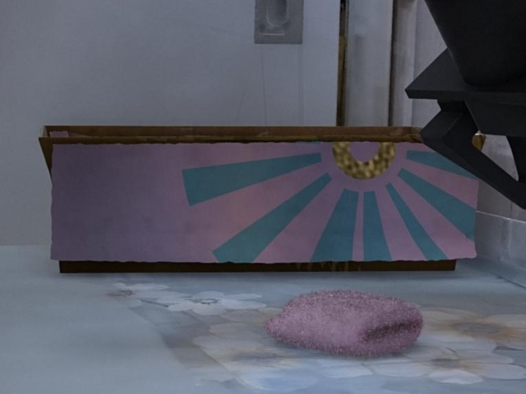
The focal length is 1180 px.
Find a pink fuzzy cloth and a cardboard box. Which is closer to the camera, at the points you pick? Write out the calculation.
Pink fuzzy cloth: pixel (377, 330), depth ≈ 62.1 cm
Cardboard box: pixel (236, 206), depth ≈ 86.0 cm
Comparison: 62.1 < 86.0
Closer to the camera: pink fuzzy cloth
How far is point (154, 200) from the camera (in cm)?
85.0
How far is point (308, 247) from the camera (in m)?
0.870
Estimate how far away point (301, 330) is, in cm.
61.0
